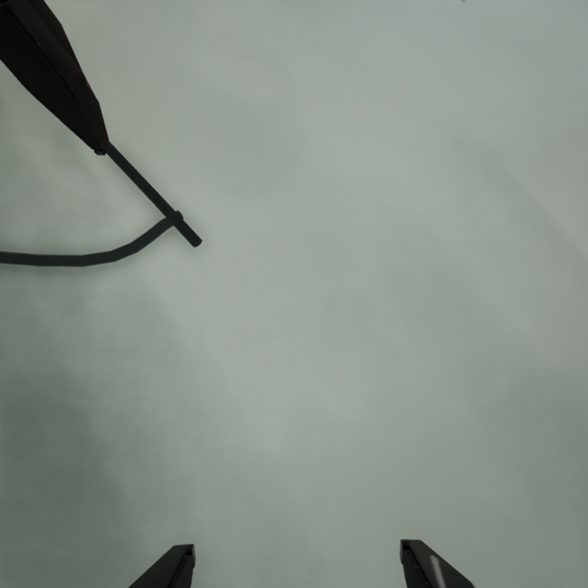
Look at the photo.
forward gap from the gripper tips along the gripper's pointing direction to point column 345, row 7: 28 centimeters
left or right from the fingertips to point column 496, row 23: right
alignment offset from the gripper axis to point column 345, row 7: right 4 centimeters and up 21 centimeters
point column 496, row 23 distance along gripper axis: 30 centimeters
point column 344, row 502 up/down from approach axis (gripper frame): down 5 centimeters
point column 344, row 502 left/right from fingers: right 2 centimeters
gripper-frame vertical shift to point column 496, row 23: up 21 centimeters
